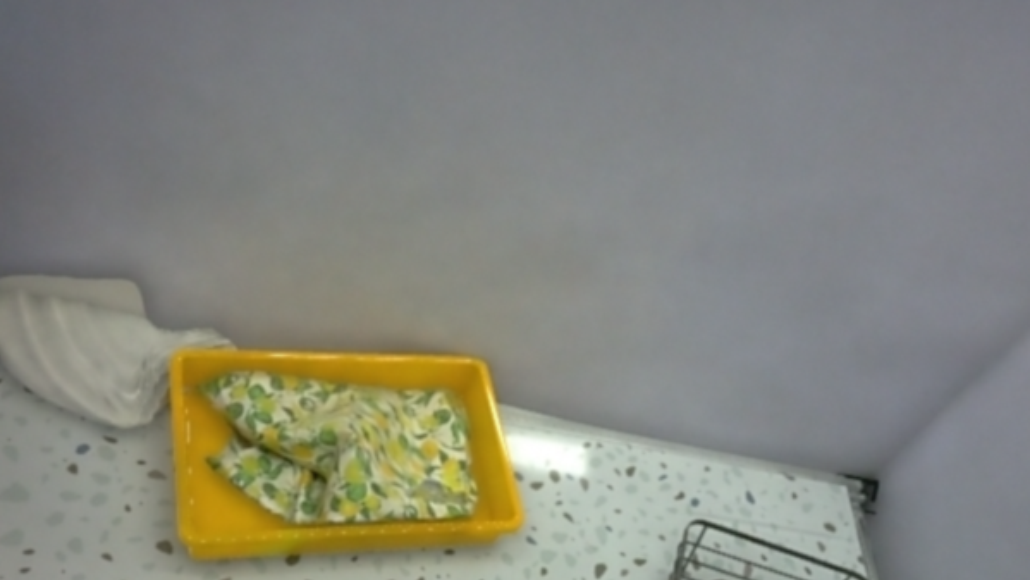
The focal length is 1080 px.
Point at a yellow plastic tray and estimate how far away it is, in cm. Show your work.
Location: (222, 518)
Edges: (173, 455), (505, 438)
Size in pixels = sqrt((505 - 173)^2 + (455 - 438)^2) = 332 px
Actual size ≈ 37.5 cm
Distance from the camera = focal length * actual size / size in pixels = 1080 * 37.5 / 332 = 122.0 cm
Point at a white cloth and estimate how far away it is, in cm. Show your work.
Location: (38, 326)
Edges: (58, 406), (131, 282)
Size in pixels = sqrt((131 - 58)^2 + (406 - 282)^2) = 144 px
Actual size ≈ 15.4 cm
Distance from the camera = focal length * actual size / size in pixels = 1080 * 15.4 / 144 = 115.5 cm
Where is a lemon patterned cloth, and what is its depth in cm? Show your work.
Location: (370, 453)
Edges: (225, 449), (471, 449)
Size in pixels = 471 - 225 = 246 px
Actual size ≈ 28.2 cm
Distance from the camera = focal length * actual size / size in pixels = 1080 * 28.2 / 246 = 123.8 cm
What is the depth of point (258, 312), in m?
1.265
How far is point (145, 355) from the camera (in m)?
1.223
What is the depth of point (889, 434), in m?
1.513
